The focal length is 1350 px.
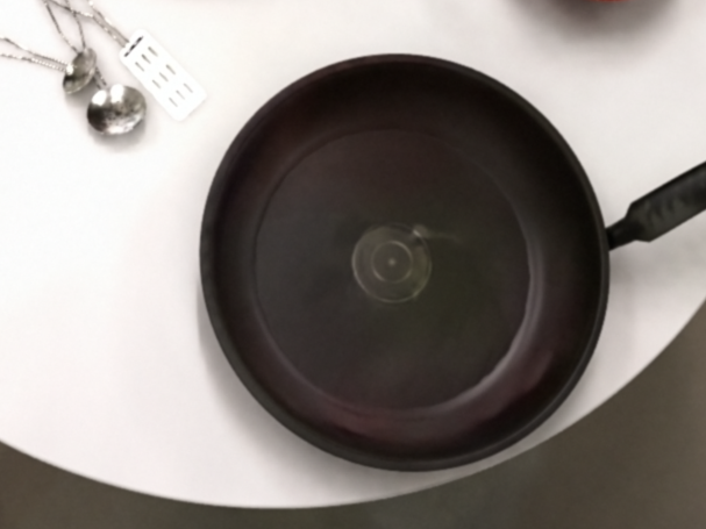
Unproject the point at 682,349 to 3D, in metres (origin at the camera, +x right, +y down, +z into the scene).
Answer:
(0.463, 0.119, 1.899)

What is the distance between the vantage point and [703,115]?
1136mm

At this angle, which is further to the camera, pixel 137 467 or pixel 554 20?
pixel 554 20

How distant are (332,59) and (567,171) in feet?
0.68

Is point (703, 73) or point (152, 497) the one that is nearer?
point (703, 73)

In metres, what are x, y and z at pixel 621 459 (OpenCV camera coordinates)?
(0.370, 0.269, 1.856)

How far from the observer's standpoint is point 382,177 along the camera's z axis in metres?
1.06

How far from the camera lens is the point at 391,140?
3.512 ft

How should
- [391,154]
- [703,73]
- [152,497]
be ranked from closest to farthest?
[391,154] < [703,73] < [152,497]

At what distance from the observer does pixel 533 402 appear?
3.367 feet

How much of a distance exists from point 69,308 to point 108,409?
81mm

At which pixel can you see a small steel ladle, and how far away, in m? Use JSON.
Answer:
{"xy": [73, 77], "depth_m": 1.027}

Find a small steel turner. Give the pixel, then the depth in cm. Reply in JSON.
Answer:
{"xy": [137, 42], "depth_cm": 104.0}

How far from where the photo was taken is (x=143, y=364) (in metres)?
1.01

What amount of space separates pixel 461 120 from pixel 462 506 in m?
0.85

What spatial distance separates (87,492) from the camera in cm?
170.0

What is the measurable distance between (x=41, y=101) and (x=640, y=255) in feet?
1.62

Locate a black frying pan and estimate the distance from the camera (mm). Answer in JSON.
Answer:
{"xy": [430, 233], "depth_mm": 1066}

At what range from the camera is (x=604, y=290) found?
3.391 feet

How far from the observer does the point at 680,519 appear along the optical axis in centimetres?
186.2
